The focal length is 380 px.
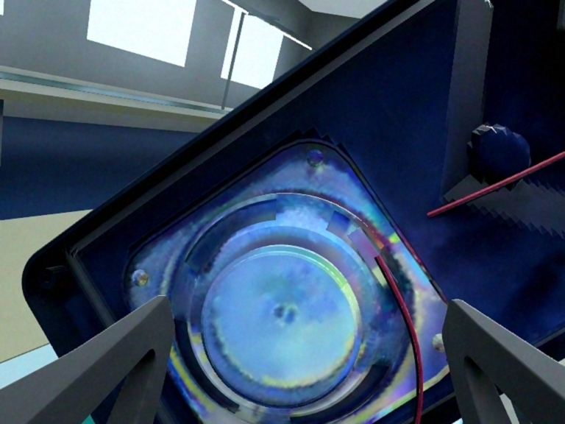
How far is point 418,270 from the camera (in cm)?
13.6

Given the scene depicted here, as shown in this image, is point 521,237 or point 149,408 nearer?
point 149,408

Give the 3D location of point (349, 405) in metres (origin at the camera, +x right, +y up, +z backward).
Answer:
(0.024, -0.068, -0.133)

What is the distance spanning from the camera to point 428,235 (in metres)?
0.138

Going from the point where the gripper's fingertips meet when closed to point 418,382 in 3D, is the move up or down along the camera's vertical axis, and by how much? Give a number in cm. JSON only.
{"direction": "down", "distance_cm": 2.6}

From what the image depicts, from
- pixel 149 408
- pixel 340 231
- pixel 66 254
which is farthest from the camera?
pixel 66 254

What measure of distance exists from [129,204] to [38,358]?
43.5 centimetres

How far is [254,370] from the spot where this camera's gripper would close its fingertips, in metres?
0.024

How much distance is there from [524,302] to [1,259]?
75.9 cm

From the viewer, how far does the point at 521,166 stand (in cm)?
14.3

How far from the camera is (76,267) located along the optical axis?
0.156m

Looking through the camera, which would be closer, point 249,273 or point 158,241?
point 249,273

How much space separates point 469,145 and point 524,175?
25 mm

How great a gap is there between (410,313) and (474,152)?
66 millimetres

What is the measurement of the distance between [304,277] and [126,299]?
74mm

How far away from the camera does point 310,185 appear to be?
14.0 centimetres

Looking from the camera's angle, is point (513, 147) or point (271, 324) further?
point (513, 147)

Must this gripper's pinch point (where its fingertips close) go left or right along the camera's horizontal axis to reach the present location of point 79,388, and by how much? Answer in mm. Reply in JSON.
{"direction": "left", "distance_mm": 43}

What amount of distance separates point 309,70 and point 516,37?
8.6 centimetres

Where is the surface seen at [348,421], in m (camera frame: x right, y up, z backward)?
(0.024, -0.076, -0.137)

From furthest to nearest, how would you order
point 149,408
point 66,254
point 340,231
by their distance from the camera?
1. point 66,254
2. point 340,231
3. point 149,408

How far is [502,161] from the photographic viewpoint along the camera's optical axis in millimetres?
143

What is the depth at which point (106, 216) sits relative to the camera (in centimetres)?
15.5

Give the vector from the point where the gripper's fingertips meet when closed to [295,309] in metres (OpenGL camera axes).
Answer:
(-0.003, 0.000, -0.003)

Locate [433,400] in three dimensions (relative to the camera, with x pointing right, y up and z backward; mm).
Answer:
(55, -69, -138)

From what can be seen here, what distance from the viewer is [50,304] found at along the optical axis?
0.160 meters

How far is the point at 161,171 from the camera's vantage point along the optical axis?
0.151 metres
